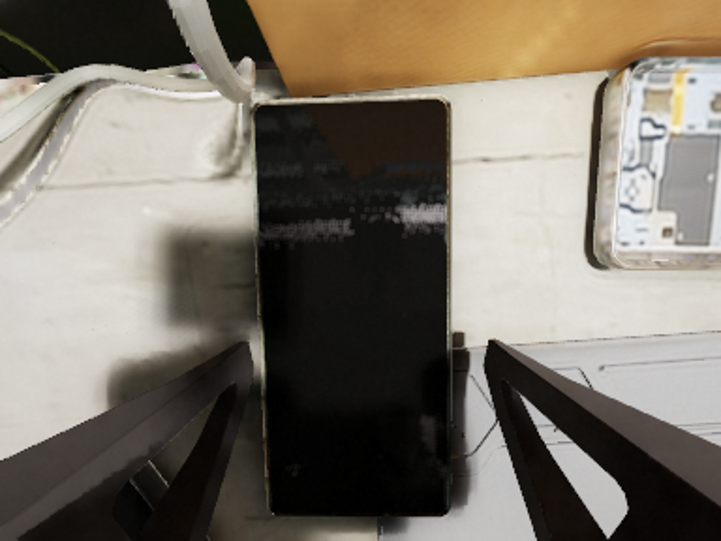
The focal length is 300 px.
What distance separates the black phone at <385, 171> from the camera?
Around 0.114 metres
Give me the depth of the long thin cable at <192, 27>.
Around 0.046 metres
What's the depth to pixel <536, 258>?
Around 0.128 metres
